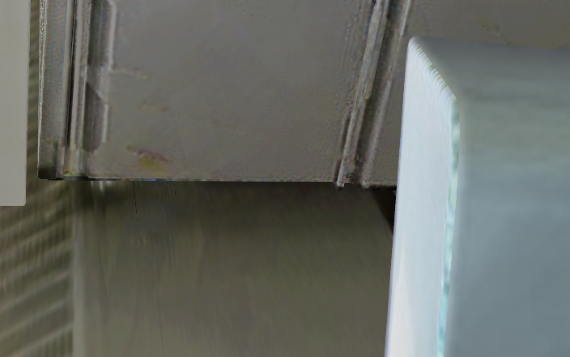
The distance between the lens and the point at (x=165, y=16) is 38.9 inches.
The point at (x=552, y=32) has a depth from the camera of 43.2 inches.
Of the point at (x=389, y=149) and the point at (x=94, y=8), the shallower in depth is the point at (x=94, y=8).
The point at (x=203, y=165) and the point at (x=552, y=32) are 16.4 inches apart.
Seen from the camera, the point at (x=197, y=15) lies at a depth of 39.2 inches.
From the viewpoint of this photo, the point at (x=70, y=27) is 38.4 inches away.
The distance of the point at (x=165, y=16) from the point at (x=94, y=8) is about 2.8 inches.
